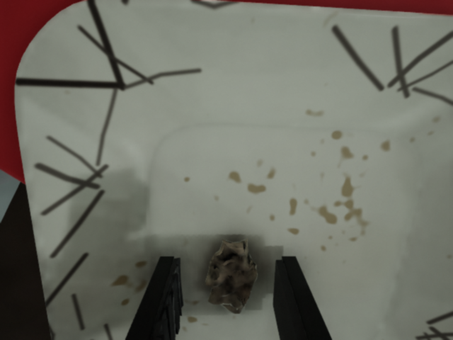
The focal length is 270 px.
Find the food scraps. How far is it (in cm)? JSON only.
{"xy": [231, 291], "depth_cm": 13.4}
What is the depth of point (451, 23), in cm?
9.0
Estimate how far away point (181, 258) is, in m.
0.139
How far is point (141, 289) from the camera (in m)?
0.142
